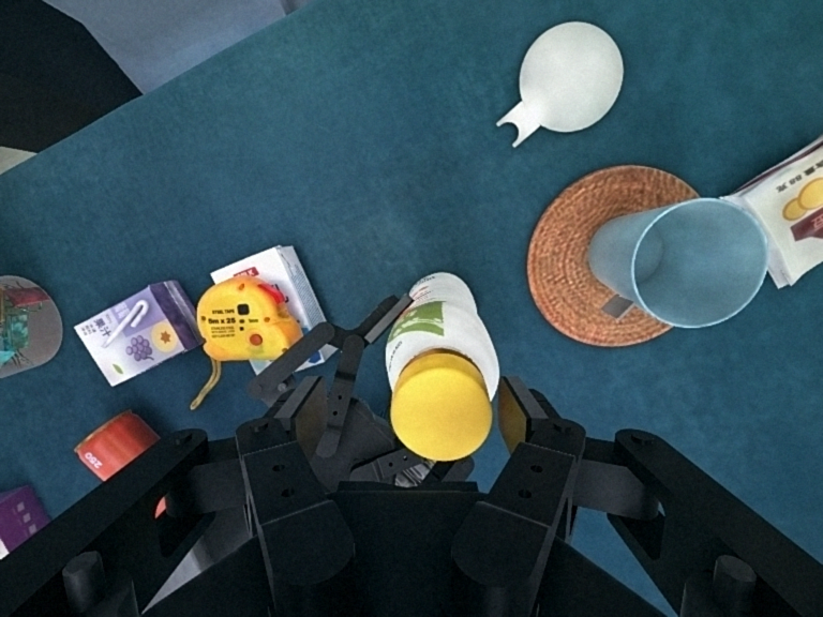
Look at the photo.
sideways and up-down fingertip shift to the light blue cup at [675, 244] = 21 cm to the right and 5 cm up
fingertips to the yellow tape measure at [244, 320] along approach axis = 14 cm
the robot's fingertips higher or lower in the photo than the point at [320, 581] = higher
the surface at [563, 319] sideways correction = 13 cm to the right
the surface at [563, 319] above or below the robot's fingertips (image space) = above
